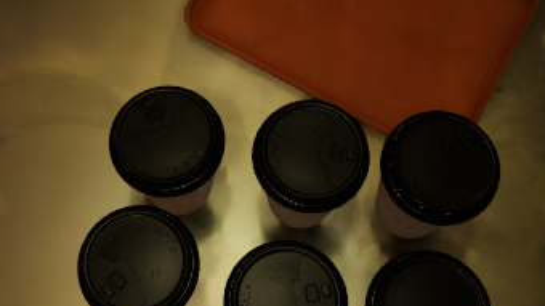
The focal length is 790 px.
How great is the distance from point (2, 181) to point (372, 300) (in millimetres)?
374

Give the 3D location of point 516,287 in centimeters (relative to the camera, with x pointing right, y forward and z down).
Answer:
(21.9, 72.5, 12.1)

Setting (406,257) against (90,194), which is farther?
(90,194)

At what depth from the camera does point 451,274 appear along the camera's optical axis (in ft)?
1.91

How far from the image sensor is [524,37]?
801 mm

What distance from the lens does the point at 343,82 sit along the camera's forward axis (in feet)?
2.55

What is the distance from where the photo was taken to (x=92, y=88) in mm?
770

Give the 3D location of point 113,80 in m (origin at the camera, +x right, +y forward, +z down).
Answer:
(-0.158, 0.773, -0.072)

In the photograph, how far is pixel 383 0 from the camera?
80.6 centimetres

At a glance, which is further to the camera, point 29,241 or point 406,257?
point 29,241

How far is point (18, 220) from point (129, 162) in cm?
19.1

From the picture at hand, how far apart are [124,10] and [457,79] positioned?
1.118 feet

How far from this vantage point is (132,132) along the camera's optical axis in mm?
605

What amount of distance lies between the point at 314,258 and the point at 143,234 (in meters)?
0.13

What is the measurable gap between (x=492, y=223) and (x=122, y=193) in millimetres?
346

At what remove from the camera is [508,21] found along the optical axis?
80.3cm

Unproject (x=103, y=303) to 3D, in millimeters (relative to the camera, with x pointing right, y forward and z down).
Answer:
(-122, 564, 108)

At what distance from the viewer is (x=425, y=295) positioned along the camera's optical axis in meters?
0.57

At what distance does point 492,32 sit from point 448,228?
8.15 inches

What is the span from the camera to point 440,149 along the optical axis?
609 millimetres
